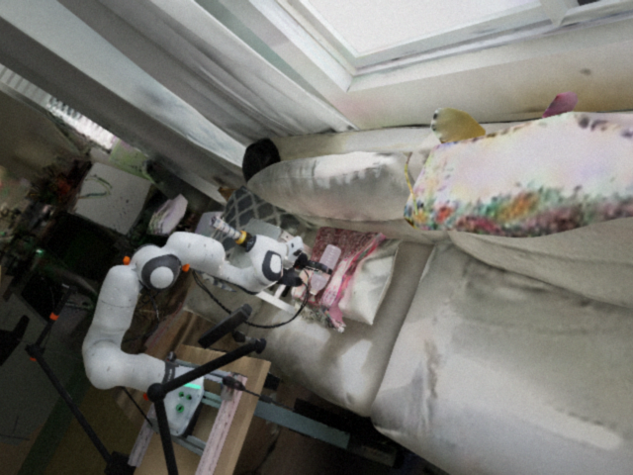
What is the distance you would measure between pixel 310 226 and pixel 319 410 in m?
0.849

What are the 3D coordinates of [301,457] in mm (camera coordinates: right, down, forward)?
(-74, 1048, 2354)

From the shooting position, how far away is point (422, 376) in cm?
153.8

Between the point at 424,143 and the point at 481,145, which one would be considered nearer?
the point at 481,145

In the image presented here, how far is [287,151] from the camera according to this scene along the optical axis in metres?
2.279

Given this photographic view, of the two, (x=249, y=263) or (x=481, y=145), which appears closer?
(x=481, y=145)

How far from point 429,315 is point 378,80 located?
2.609ft

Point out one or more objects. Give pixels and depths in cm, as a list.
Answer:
- floral textile (514, 200): 111.6 cm
- pillow (378, 271): 173.3 cm

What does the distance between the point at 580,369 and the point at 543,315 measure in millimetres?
178

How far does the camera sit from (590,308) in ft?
4.250

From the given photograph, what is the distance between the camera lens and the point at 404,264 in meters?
1.843

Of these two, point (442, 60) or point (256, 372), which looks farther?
point (256, 372)

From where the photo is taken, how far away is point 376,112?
1.812 meters

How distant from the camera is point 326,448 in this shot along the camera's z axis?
2.271 metres

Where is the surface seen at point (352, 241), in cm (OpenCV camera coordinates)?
(13.7, 1.7, 188.7)

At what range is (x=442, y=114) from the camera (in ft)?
4.251

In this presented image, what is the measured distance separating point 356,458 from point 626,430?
126.3cm

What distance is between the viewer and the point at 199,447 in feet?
5.047
